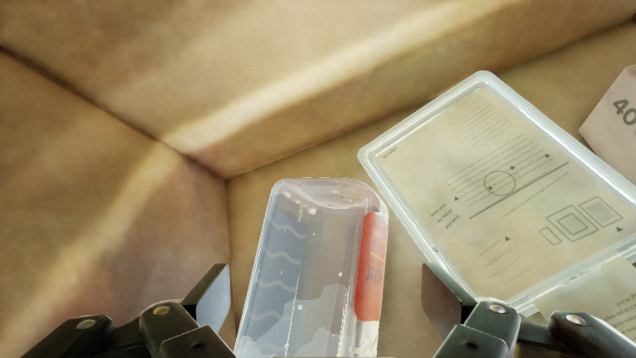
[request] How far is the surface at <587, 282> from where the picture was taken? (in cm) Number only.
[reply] 13.1
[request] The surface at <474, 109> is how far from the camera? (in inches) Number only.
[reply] 7.1
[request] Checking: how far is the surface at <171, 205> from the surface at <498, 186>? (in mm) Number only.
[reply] 189
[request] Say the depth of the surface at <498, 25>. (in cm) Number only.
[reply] 17.2
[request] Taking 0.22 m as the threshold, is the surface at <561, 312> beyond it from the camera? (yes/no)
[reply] no
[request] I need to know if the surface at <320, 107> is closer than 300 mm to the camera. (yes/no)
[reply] yes
